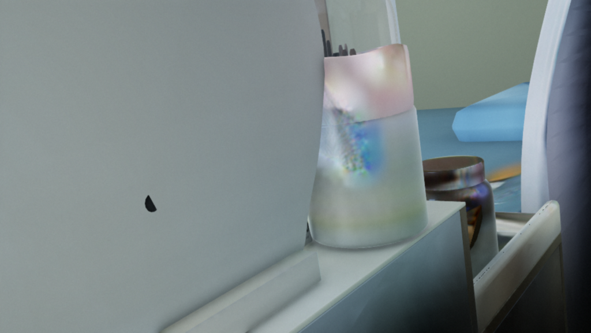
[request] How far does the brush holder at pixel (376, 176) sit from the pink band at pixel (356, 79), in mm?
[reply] 82
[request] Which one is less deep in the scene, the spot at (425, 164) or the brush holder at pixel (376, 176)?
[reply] brush holder at pixel (376, 176)
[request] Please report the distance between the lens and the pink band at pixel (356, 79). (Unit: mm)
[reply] 489
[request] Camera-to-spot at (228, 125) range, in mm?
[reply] 405
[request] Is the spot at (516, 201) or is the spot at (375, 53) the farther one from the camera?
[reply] spot at (516, 201)
